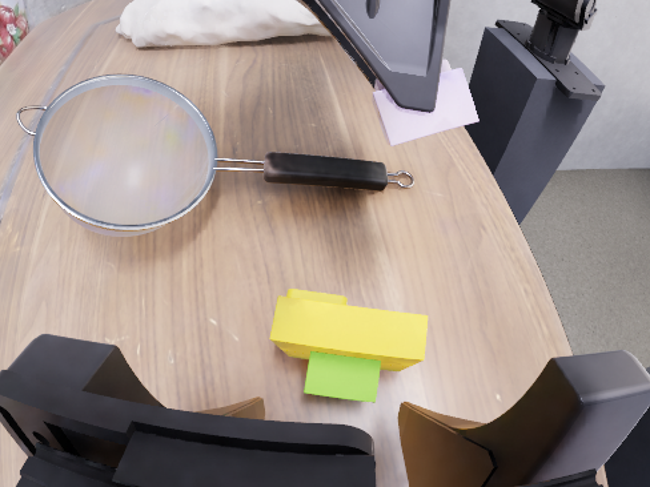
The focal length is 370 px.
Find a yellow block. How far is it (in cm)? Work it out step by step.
Position in the image: (377, 342)
Edges: (270, 336), (423, 359)
Apparent size = sqrt((423 - 270)^2 + (359 - 336)^2) = 155 px
Actual size ≈ 6.3 cm
Distance = focal length * actual size / apparent size = 370 * 6.3 / 155 = 15.0 cm
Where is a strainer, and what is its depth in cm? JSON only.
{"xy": [111, 143], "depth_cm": 25.0}
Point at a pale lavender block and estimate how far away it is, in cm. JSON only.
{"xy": [406, 127], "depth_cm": 11.3}
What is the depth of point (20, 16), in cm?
50.3
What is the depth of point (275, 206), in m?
0.26
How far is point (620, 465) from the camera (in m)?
0.28
